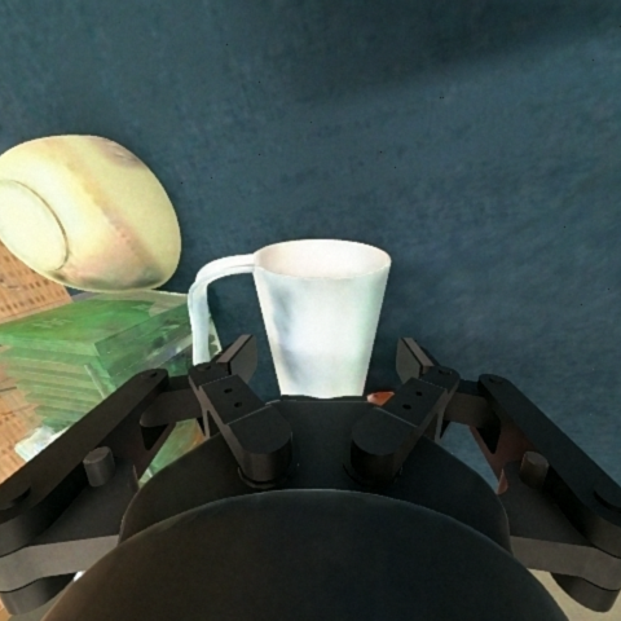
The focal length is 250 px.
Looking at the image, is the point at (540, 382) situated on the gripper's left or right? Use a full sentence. The side of the gripper that the point at (540, 382) is on is the right.
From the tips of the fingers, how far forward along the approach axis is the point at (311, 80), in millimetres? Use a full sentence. The fingertips would come level with the point at (311, 80) after a forward move of 32 millimetres.
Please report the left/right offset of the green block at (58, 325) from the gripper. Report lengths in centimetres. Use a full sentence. The side-to-side move that centers the gripper on the green block at (58, 325) is 17 centimetres left.
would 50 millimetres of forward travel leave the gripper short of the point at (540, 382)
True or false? False.
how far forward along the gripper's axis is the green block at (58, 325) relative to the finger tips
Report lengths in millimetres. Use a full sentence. To be level with the green block at (58, 325), the gripper must still advance 8 millimetres.
